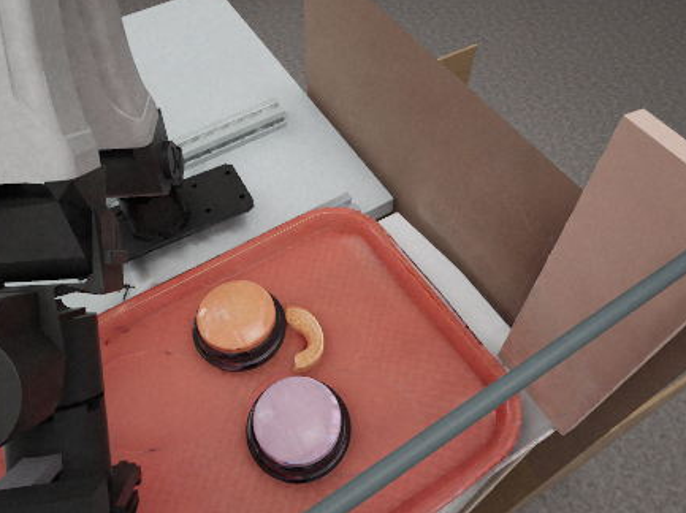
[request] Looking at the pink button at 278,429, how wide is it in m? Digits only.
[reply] 0.085
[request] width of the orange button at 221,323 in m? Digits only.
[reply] 0.083
